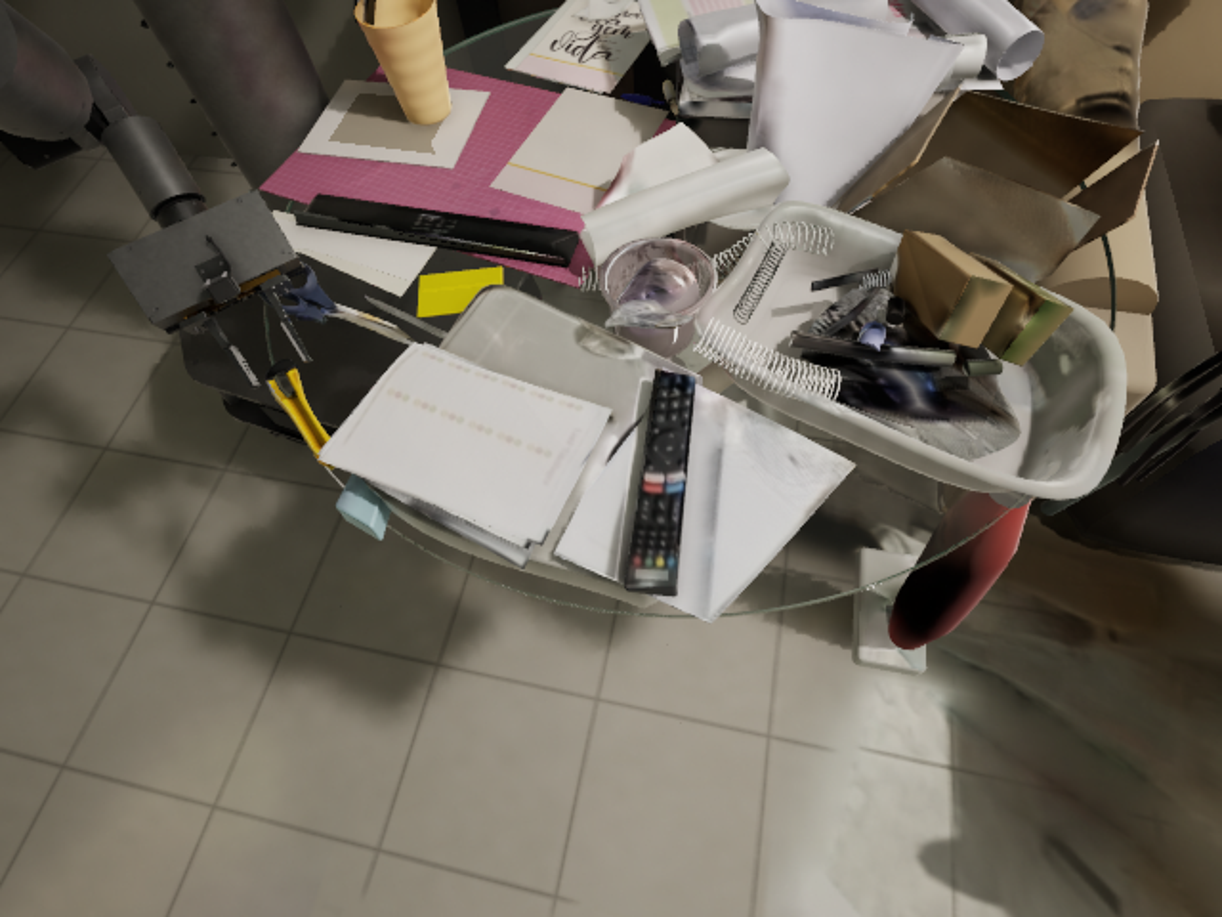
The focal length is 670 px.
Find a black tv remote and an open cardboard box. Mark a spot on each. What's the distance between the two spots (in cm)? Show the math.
Black tv remote: pixel (671, 472), depth ≈ 54.0 cm
Open cardboard box: pixel (999, 197), depth ≈ 59.2 cm
Offset in the image plane ≈ 38.2 cm
Depth offset = 59.2 - 54.0 = 5.2 cm
Straight-line distance = √(offset in the image plane² + depth offset²) = √(38.2² + 5.2²) = 38.6 cm
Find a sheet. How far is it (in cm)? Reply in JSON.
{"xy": [380, 138], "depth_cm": 87.1}
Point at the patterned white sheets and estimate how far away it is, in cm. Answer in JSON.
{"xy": [466, 453], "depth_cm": 57.7}
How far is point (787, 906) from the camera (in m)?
1.063
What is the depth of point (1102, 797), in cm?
110.8
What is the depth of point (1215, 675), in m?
1.187
